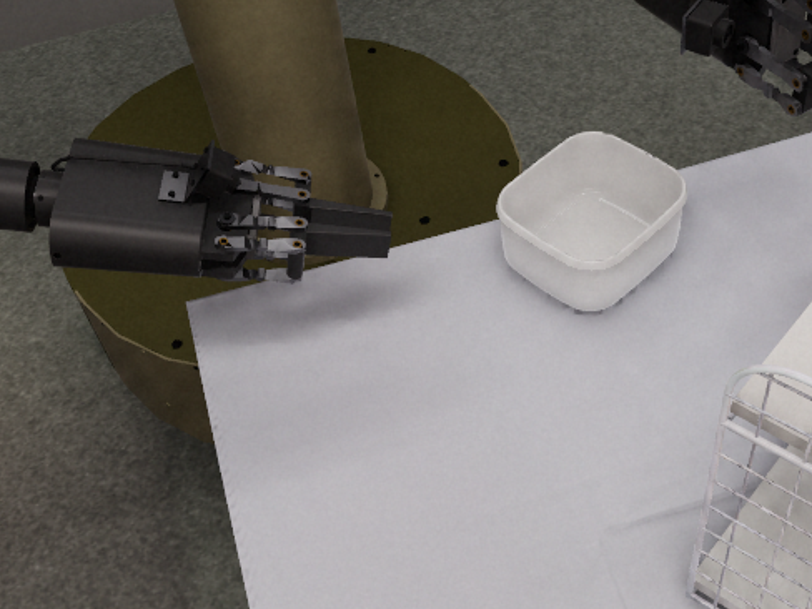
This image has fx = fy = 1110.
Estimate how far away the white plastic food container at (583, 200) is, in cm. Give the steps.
Physical size: about 13.7 cm
Opposite edges: (524, 277), (658, 158)
Apparent size = sqrt((658 - 524)^2 + (277 - 158)^2) = 179 px
Distance = focal length * physical size / apparent size = 1110 * 13.7 / 179 = 85.0 cm
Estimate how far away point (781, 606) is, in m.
0.654
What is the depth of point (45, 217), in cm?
71.4
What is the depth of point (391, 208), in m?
1.309
